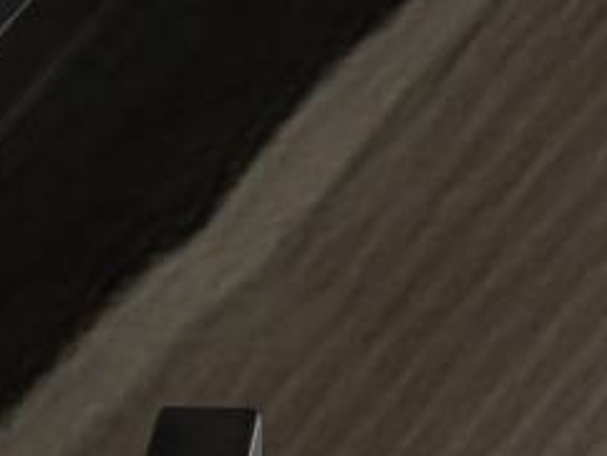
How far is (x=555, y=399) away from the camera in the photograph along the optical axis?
0.978ft

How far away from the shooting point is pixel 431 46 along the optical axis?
11.94 inches

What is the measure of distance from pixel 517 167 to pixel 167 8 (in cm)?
6.0

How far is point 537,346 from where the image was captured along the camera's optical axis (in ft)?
0.98

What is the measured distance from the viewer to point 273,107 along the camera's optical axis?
306 mm

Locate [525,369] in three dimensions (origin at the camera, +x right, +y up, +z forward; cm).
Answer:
(2.9, -1.9, 29.7)

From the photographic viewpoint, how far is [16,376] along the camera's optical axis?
301 millimetres

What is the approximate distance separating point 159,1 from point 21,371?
0.06 m

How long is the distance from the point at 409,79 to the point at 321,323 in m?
0.04

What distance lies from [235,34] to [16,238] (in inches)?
1.63

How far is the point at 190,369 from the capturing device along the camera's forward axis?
0.30 metres

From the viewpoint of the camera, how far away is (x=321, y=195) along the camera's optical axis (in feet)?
0.98

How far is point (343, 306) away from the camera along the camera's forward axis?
296mm

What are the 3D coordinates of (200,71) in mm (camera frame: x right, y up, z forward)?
(-14, 22, 314)

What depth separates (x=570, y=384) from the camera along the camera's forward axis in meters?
0.30

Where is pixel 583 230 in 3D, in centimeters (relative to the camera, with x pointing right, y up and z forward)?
(3.7, 0.0, 29.9)
